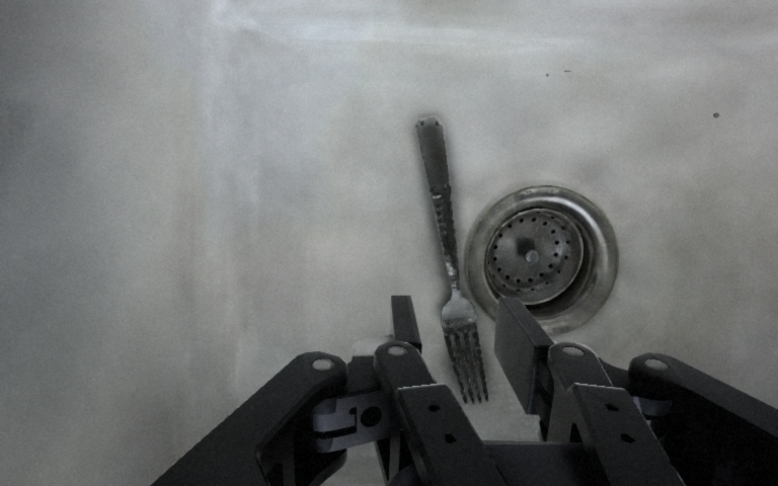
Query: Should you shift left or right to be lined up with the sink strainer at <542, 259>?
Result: For the sink strainer at <542, 259>, it's right.
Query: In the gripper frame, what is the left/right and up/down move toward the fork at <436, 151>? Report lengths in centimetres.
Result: The gripper should go 1.9 centimetres right and 4.4 centimetres up.
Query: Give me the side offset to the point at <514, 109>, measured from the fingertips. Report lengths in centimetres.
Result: For the point at <514, 109>: 7.7 centimetres right.
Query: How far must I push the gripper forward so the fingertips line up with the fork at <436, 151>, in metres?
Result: 0.189 metres from the fingertips.
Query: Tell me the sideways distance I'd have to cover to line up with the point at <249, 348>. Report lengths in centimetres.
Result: 11.6 centimetres left, roughly.
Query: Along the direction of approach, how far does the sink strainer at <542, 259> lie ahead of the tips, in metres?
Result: That'd be 0.217 metres.
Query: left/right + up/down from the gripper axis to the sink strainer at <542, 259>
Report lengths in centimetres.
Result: In the tool frame, pointing the fingers straight at the sink strainer at <542, 259> calls for a shift of 11.4 centimetres right and 4.7 centimetres down.
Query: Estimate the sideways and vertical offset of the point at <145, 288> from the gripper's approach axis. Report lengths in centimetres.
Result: To center the point at <145, 288> on the tool axis, the gripper moves 15.7 centimetres left and 2.6 centimetres down.
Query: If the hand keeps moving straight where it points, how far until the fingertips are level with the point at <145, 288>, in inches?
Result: Around 4.3 inches forward.
